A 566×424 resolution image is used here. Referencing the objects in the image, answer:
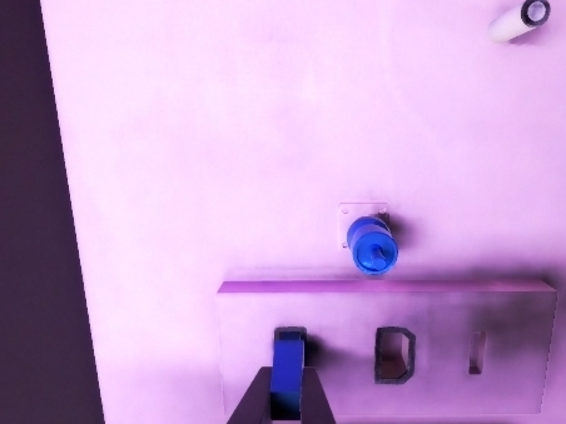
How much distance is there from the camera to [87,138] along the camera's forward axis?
0.122 metres

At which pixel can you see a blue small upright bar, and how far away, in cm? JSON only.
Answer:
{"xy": [281, 393], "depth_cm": 10.3}

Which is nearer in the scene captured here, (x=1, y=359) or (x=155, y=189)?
(x=155, y=189)

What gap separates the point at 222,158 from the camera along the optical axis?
0.389ft

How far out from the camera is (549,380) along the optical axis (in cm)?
12.7

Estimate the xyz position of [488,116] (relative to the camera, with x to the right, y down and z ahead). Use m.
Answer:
(0.068, -0.032, 0.105)

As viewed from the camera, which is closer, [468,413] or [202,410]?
[468,413]

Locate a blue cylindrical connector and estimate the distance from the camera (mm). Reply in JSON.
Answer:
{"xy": [375, 250], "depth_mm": 92}

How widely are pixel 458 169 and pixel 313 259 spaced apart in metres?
0.059

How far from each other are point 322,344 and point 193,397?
59 mm

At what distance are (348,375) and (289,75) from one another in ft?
0.347

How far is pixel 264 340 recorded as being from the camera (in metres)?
0.124

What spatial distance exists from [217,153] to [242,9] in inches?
1.80

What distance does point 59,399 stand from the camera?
0.519 feet

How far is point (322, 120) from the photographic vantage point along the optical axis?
11.2cm

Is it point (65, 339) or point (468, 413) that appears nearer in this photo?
point (468, 413)

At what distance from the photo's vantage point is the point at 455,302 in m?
0.113

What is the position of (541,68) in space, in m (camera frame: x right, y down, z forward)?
(0.083, -0.046, 0.100)

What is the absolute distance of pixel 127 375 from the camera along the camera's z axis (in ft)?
0.473
